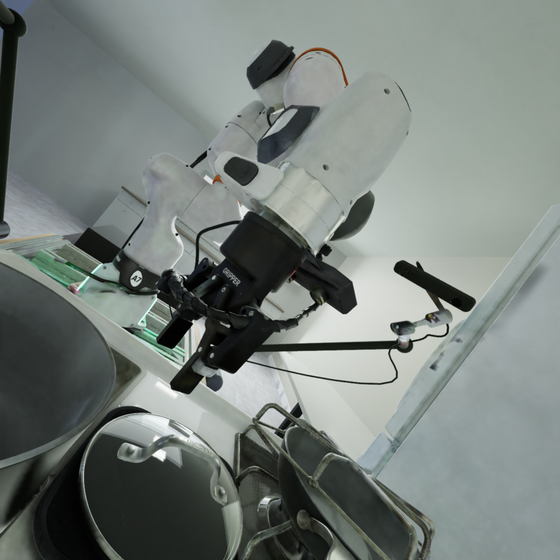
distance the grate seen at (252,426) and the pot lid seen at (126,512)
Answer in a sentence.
My estimate is 25.3 centimetres.

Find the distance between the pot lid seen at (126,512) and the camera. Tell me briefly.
20.8 centimetres.

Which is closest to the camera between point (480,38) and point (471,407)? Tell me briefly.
Point (471,407).

